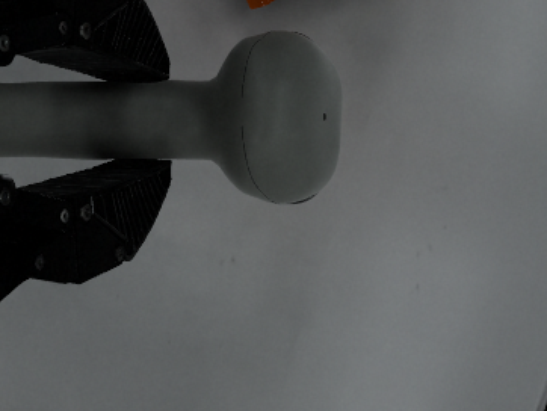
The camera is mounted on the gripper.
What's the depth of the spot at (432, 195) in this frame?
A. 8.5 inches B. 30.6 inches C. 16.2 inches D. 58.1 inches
C. 16.2 inches
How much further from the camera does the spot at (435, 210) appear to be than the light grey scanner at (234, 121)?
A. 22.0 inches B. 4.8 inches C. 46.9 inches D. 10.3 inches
D. 10.3 inches
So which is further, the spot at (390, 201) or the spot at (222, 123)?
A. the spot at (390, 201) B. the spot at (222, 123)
A. the spot at (390, 201)
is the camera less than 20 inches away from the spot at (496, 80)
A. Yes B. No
A. Yes
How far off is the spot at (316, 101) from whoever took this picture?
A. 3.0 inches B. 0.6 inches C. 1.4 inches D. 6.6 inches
D. 6.6 inches
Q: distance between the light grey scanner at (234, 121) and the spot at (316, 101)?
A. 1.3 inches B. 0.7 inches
A. 1.3 inches
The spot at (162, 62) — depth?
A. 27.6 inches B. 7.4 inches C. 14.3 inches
B. 7.4 inches
